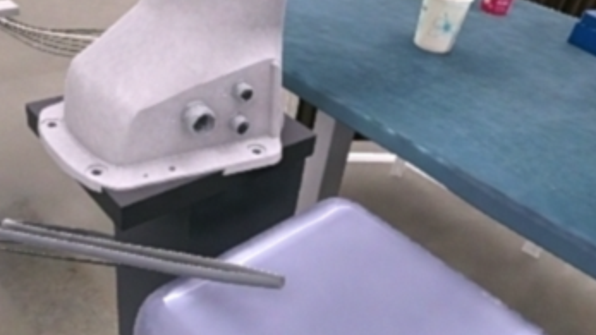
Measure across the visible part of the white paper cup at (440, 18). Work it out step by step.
Physical span ~ 5.7 cm
Endpoints: (420, 14), (461, 22)
Span in pixels = sqrt((461 - 420)**2 + (22 - 14)**2) = 42 px
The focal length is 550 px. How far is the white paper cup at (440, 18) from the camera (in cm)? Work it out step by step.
Depth = focal length * physical span / span in pixels = 550 * 5.7 / 42 = 74.6 cm
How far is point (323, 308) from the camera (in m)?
0.331
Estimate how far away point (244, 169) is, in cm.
46.0
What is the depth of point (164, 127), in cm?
42.3
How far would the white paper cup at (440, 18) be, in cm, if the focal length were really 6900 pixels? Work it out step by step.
Depth = focal length * physical span / span in pixels = 6900 * 5.7 / 42 = 936.4 cm
